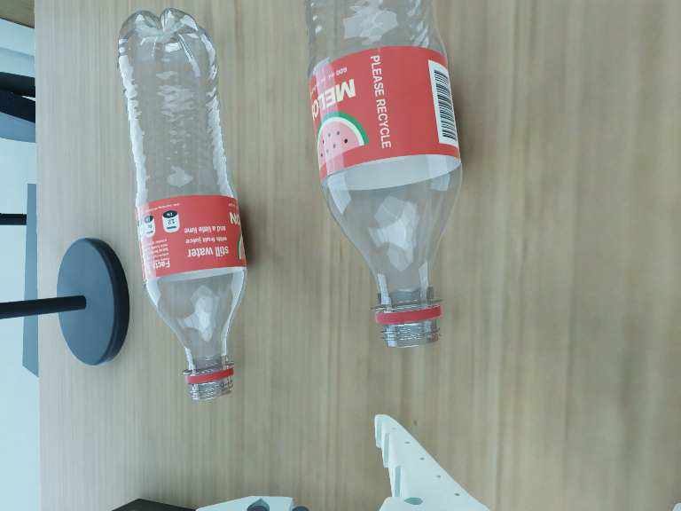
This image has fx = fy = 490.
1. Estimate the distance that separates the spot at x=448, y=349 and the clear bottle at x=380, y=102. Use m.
about 0.125 metres
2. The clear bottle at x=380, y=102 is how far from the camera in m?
about 0.193 metres
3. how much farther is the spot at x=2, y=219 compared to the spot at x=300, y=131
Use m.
about 0.814 metres
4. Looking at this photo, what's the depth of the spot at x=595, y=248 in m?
about 0.202 metres
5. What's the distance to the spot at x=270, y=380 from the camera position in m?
about 0.323 metres
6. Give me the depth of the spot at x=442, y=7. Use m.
about 0.240 metres
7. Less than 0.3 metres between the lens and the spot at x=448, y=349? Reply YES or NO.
YES
